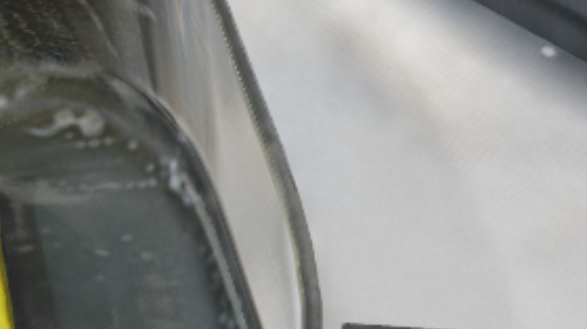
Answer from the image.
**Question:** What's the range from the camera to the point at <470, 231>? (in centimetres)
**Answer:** 38.0cm.

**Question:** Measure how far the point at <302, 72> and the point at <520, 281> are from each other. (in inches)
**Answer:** 4.3in.

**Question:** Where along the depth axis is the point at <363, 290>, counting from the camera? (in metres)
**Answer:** 0.370m.

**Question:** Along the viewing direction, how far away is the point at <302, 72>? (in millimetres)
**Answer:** 418mm.

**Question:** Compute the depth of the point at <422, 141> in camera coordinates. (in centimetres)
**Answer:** 40.0cm.

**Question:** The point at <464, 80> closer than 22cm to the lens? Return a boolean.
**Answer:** False

